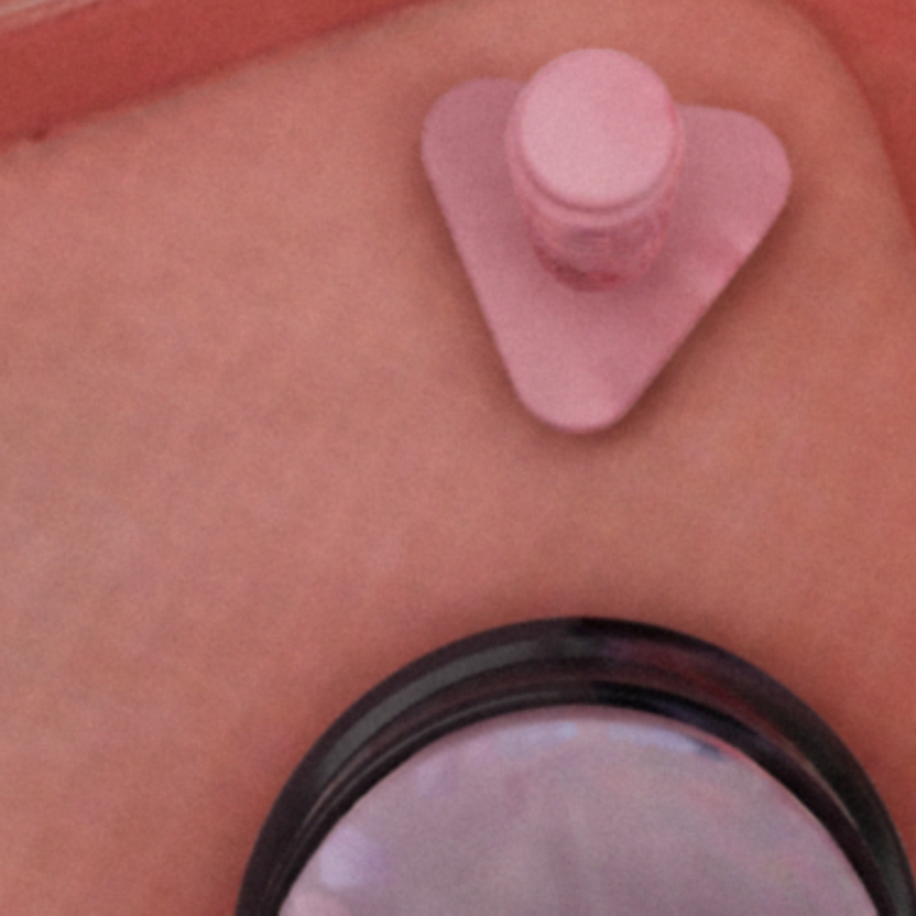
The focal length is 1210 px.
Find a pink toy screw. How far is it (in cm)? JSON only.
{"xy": [589, 265], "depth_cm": 13.9}
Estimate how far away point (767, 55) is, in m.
0.17
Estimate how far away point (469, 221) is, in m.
0.16
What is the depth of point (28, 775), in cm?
16.2
